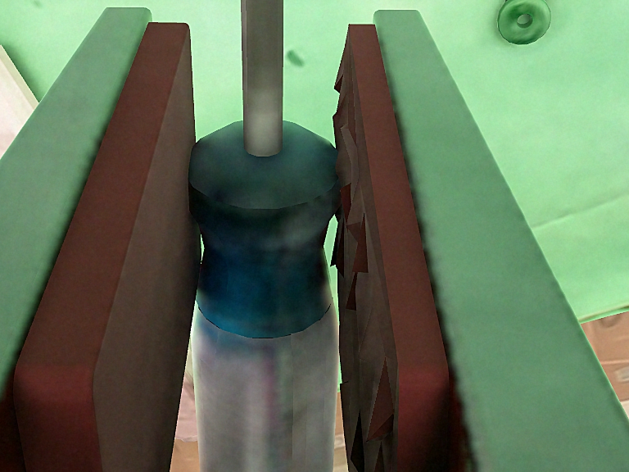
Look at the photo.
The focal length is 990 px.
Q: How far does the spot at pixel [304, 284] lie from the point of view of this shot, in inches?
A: Approximately 3.1 in.
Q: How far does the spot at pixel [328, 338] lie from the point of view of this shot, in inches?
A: Approximately 3.2 in.
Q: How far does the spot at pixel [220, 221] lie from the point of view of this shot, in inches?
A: Approximately 2.8 in.
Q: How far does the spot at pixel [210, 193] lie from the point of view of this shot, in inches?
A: Approximately 2.8 in.
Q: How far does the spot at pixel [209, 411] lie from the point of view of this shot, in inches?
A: Approximately 3.3 in.
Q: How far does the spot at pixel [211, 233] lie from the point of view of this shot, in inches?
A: Approximately 2.9 in.
